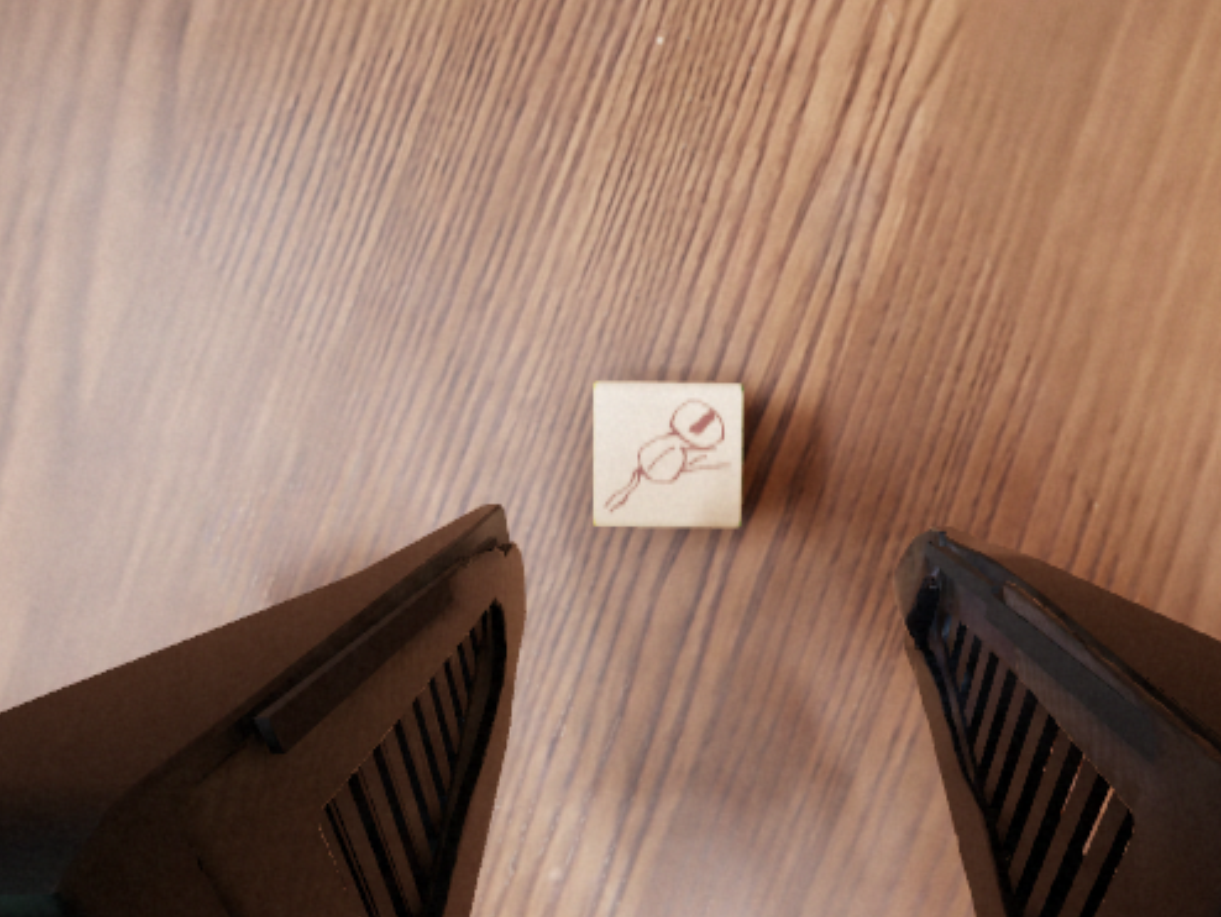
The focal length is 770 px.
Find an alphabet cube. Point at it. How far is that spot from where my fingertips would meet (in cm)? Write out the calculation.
Where the fingertips would meet: pixel (711, 557), depth ≈ 11.6 cm
Alphabet cube: pixel (646, 456), depth ≈ 15.6 cm
Ahead = object depth - fingertip depth = 15.6 - 11.6 = 4.0 cm
Right of the fingertips ≈ -1.3 cm
Down from the fingertips ≈ -1.7 cm
Straight-line distance = sqrt(ahead^2 + right^2 + down^2) = sqrt(4.0^2 + (-1.3)^2 + (-1.7)^2) = 4.5 cm
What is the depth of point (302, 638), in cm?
6.2
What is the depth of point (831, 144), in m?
0.183
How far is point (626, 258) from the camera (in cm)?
18.3
